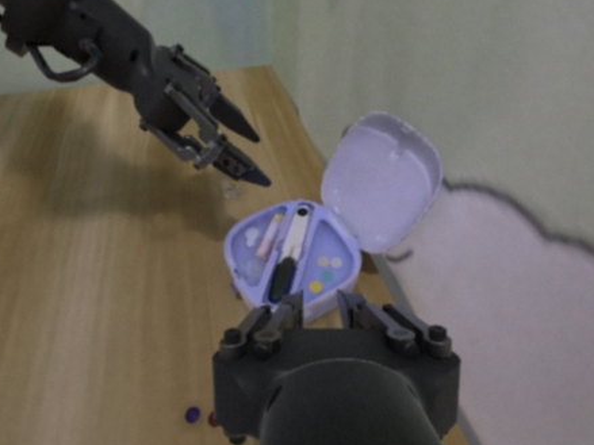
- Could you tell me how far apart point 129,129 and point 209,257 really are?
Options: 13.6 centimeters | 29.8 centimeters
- 29.8 centimeters
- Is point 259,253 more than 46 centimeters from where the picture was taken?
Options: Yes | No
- No
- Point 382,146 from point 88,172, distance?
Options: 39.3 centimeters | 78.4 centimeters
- 39.3 centimeters
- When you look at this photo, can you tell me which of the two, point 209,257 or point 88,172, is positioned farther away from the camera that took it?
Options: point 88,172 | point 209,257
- point 88,172
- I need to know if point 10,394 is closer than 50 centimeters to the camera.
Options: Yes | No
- Yes
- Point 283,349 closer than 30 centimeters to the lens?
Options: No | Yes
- Yes
